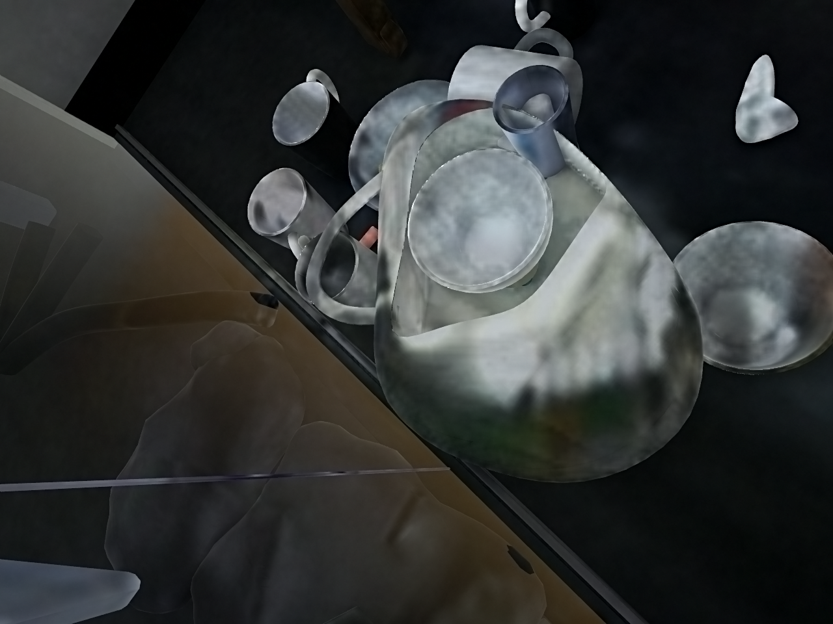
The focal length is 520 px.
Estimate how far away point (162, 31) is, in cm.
102.6
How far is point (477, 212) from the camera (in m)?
0.476
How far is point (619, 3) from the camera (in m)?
0.651
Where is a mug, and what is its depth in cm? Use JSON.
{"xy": [308, 108], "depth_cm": 73.1}
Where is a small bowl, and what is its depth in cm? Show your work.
Pixel: (472, 221)
Endpoints: (408, 220), (552, 220)
Apparent size = 552 - 408 = 144 px
Real size ≈ 12.2 cm
Distance = focal length × real size / apparent size = 520 × 12.2 / 144 = 44.1 cm
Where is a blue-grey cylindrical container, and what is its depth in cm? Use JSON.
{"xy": [539, 81], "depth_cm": 43.7}
